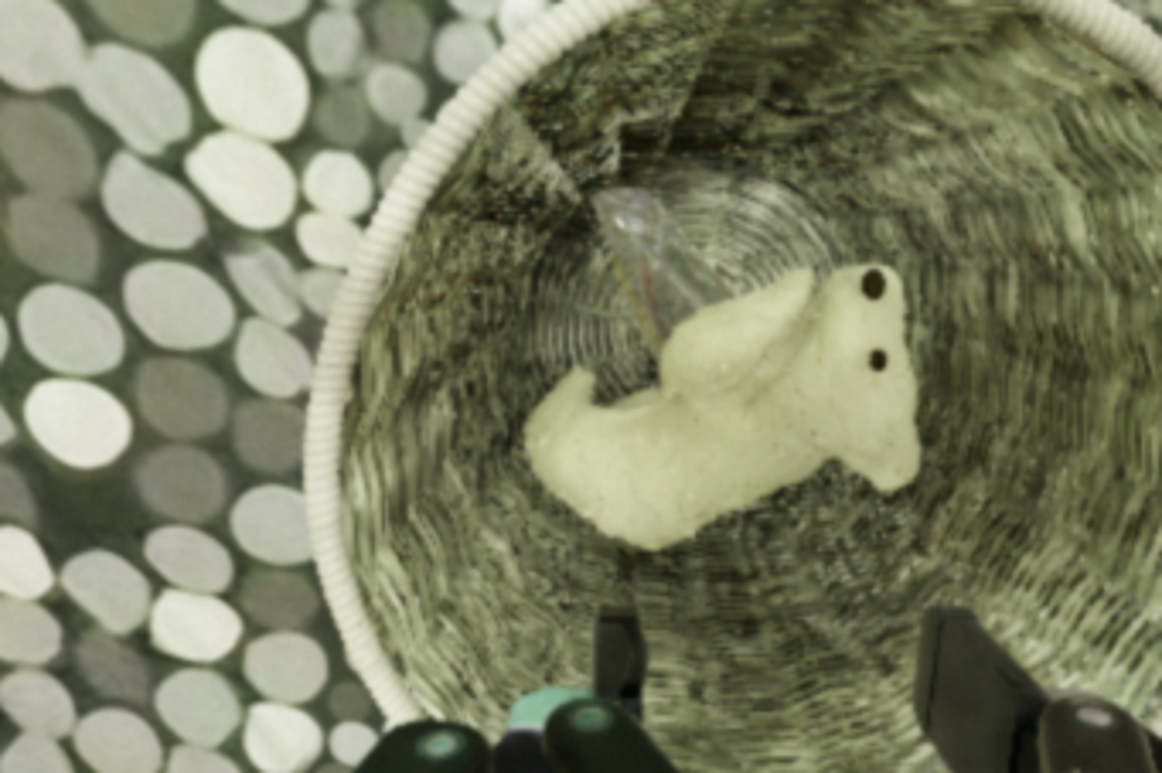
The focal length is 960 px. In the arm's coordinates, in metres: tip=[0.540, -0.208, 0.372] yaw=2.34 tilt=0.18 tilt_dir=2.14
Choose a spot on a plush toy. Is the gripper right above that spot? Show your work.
Plush toy: pixel (809, 393)
Spot straight below the gripper: (530, 329)
Error right in the picture ≈ 0.094 m
Error up in the picture ≈ -0.003 m
Picture right, in the arm's axes = (cos(yaw), sin(yaw)) = (cos(2.34), sin(2.34)) = (-0.696, 0.718)
Picture up, in the arm's axes = (-sin(yaw), cos(yaw)) = (-0.718, -0.696)
Move = error right × picture right + error up × picture up = 0.094 × (-0.696, 0.718) + (-0.003) × (-0.718, -0.696) = (-0.063, 0.070) m
New position = tip + move = (0.540, -0.208) + (-0.063, 0.070) = (0.477, -0.138) m
Length of the move = √((-0.063)² + 0.070²) = 0.094 m
Lined up (within 0.02 m)? 0.094 ≥ 0.02, so no
